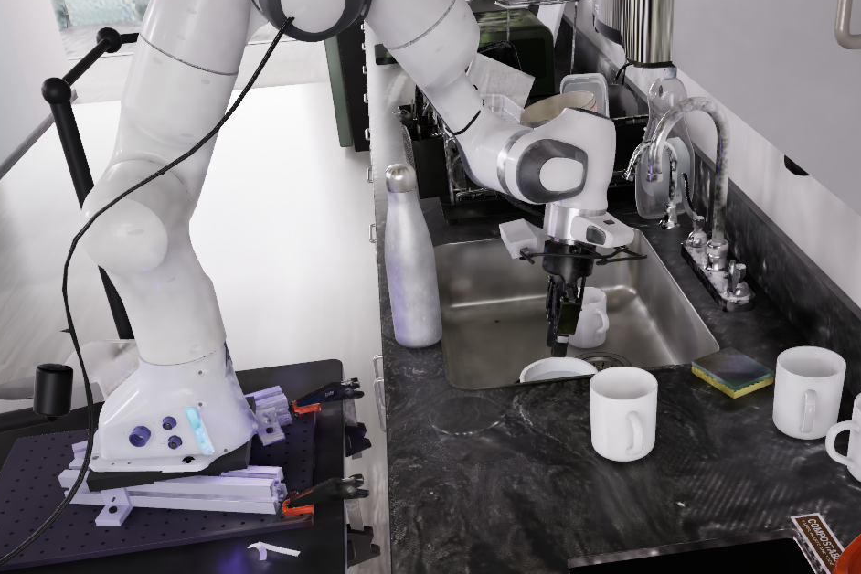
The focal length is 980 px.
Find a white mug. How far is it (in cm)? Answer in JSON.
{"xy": [622, 420], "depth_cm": 112.0}
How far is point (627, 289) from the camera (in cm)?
184.7
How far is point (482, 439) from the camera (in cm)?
121.8
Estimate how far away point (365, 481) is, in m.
2.631
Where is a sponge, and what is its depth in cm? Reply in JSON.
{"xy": [749, 378], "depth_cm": 126.7}
